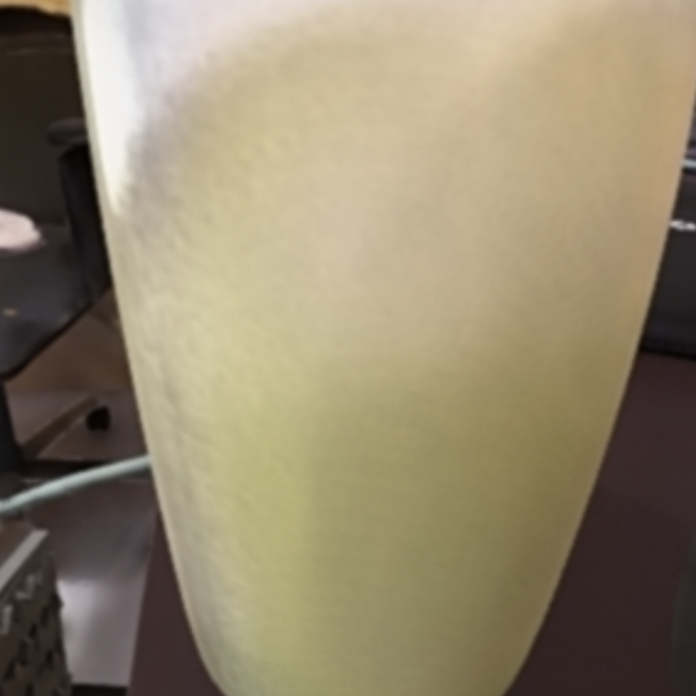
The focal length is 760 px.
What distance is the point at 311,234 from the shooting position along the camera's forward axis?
63 millimetres

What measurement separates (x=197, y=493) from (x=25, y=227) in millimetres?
1190

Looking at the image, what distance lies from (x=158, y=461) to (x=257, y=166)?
1.82 inches

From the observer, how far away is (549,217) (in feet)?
0.207

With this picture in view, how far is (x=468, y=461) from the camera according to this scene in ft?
0.245

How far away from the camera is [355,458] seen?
0.074 meters

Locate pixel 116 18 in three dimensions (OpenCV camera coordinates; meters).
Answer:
(-0.020, -0.030, 0.062)

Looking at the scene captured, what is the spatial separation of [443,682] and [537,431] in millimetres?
42

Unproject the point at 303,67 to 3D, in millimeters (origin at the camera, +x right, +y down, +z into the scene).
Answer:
(-3, -22, 56)

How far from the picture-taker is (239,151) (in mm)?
61

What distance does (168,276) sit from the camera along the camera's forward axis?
2.84 inches

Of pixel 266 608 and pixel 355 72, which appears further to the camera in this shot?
pixel 266 608

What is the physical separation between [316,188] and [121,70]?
22mm

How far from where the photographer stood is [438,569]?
0.082 m

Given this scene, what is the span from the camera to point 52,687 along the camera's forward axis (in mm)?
84

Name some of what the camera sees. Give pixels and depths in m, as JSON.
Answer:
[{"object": "green drink cup", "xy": [387, 392], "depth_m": 0.069}]

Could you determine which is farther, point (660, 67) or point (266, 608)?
point (266, 608)

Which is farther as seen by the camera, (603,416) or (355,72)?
(603,416)
